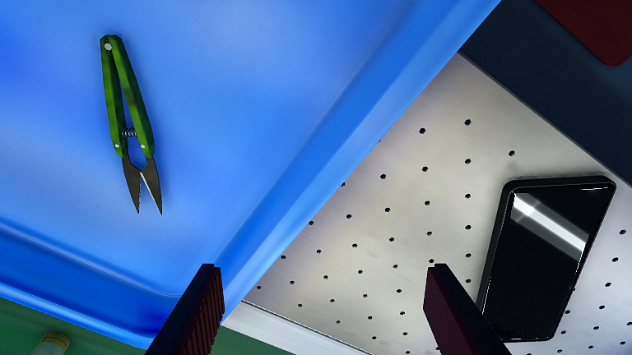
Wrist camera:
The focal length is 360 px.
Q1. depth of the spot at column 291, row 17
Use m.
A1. around 0.191 m

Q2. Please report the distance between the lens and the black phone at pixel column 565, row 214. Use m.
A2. around 0.247 m

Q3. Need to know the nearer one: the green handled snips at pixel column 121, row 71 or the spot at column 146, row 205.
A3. the green handled snips at pixel column 121, row 71

